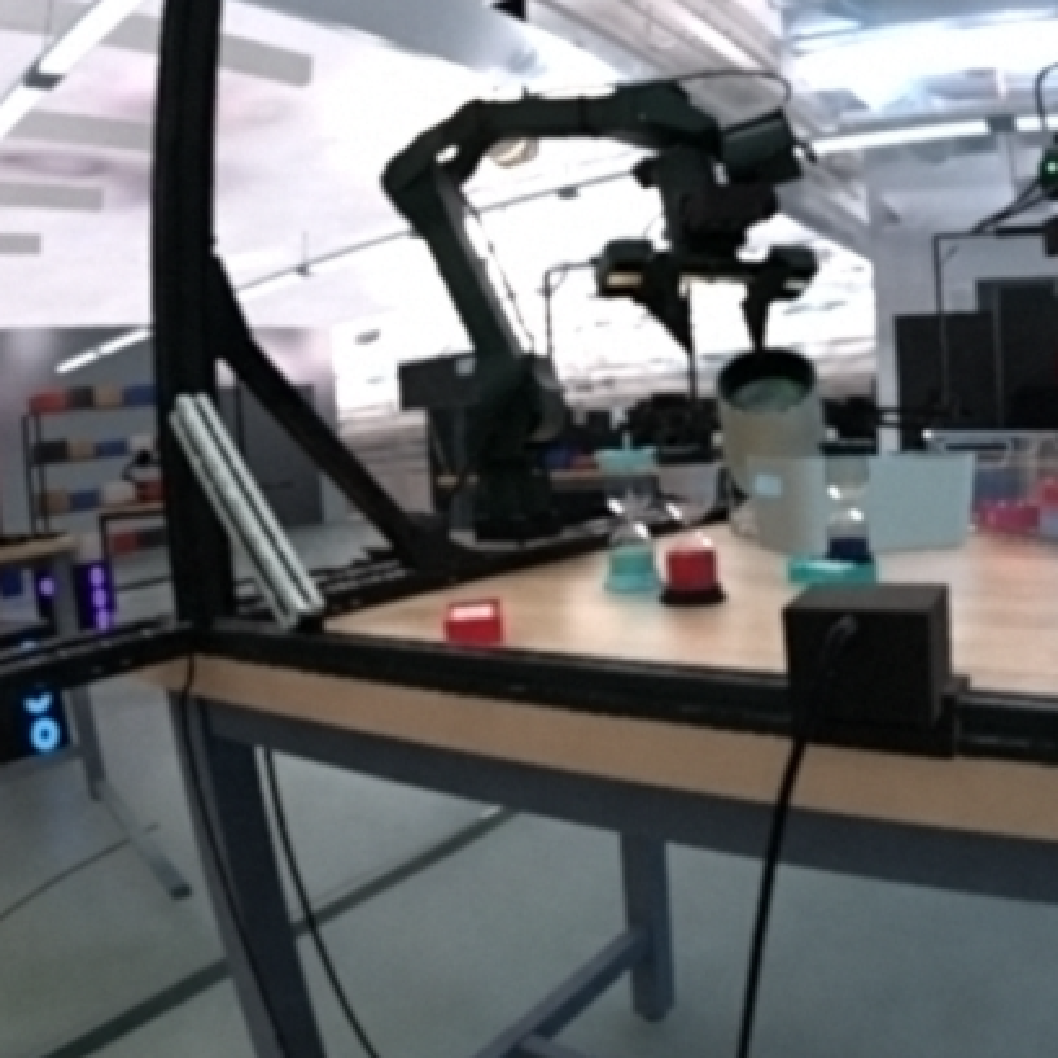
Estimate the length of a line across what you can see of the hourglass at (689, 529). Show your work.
Physical size: about 10.1 cm
Opposite edges: (685, 448), (694, 606)
Size in the image = sqrt((694 - 685)^2 + (606 - 448)^2) = 158 px
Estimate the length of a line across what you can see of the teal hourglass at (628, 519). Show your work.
Physical size: about 10.2 cm
Opposite edges: (624, 451), (633, 593)
Size in the image = sqrt((633 - 624)^2 + (593 - 451)^2) = 142 px
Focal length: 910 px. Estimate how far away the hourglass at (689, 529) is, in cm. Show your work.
Distance = focal length * physical size / size in the image = 910 * 10.1 / 158 = 58.2 cm
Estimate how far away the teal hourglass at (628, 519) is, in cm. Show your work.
Distance = focal length * physical size / size in the image = 910 * 10.2 / 142 = 65.4 cm
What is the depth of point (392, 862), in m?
1.92
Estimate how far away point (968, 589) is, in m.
0.61
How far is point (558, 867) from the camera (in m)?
1.89
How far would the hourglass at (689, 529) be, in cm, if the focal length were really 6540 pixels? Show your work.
Distance = focal length * physical size / size in the image = 6540 * 10.1 / 158 = 418.1 cm
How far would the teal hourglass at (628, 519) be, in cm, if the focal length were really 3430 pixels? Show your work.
Distance = focal length * physical size / size in the image = 3430 * 10.2 / 142 = 246.4 cm
